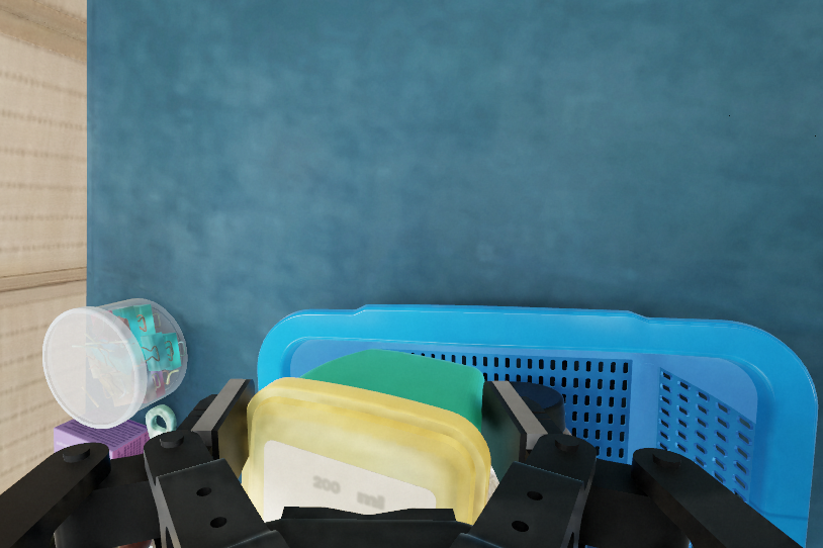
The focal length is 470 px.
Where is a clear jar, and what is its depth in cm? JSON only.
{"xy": [169, 362], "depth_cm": 40.5}
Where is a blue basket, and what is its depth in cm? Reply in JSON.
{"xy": [773, 399], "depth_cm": 20.3}
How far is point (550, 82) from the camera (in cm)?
30.2
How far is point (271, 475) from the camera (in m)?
0.14
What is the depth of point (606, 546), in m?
0.10
